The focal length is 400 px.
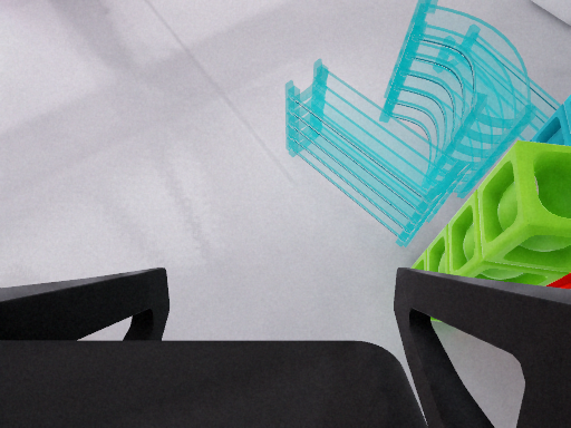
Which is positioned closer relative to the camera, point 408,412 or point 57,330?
point 408,412

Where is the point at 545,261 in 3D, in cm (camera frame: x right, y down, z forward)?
(12.7, 2.3, 19.5)

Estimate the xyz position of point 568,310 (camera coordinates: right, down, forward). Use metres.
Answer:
(0.036, 0.012, 0.051)

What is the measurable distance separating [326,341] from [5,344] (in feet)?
0.106

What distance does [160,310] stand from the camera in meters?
0.113

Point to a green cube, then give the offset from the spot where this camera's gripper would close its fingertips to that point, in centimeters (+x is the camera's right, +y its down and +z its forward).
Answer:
(435, 254), offset (11.0, 0.7, 16.8)

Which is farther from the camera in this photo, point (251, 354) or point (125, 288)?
point (125, 288)

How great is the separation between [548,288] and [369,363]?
48mm

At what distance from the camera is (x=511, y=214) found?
0.612 feet

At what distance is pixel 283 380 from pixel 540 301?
0.041 m

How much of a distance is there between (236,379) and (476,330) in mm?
54

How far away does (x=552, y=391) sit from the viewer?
0.054 m

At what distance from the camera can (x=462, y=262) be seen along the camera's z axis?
241 millimetres

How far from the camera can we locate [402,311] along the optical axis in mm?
114

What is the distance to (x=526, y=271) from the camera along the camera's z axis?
20.4 cm

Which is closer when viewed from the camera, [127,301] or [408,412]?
[408,412]

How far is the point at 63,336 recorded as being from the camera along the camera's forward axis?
0.068 m

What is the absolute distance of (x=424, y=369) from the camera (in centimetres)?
9.8
